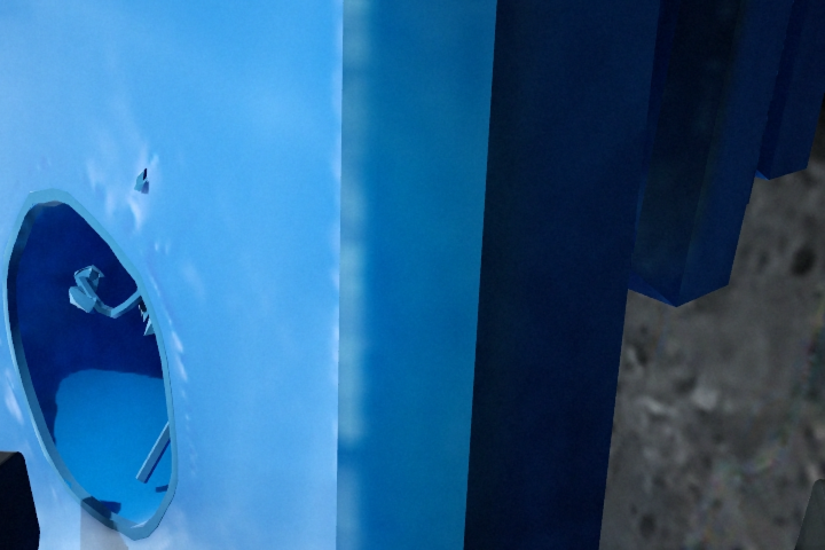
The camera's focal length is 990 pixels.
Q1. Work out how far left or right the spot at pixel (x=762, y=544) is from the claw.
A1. 0.114 meters to the right

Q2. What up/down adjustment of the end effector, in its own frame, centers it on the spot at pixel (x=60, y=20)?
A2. 0.054 meters up

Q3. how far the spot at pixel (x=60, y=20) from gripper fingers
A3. ~0.067 meters

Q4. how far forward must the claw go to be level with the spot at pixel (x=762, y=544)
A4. ~0.152 meters

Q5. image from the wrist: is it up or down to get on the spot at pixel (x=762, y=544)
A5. Down

